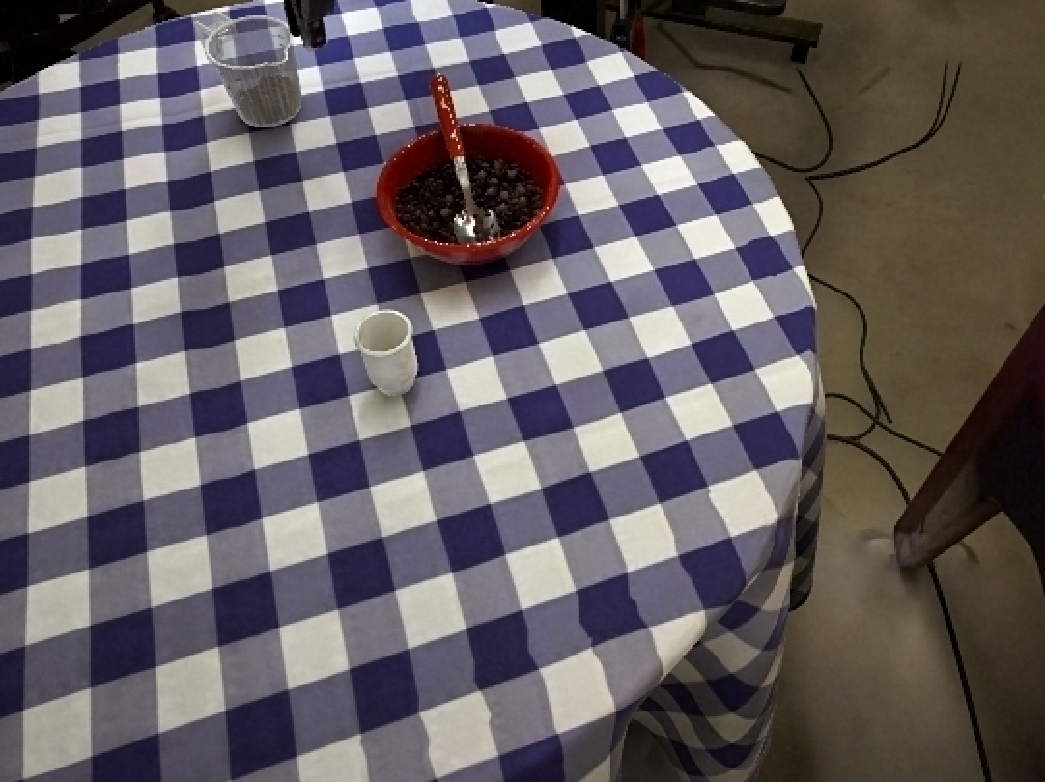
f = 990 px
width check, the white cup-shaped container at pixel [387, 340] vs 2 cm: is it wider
yes
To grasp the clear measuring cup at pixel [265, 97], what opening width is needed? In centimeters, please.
7.8
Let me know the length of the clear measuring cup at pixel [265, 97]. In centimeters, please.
11.1
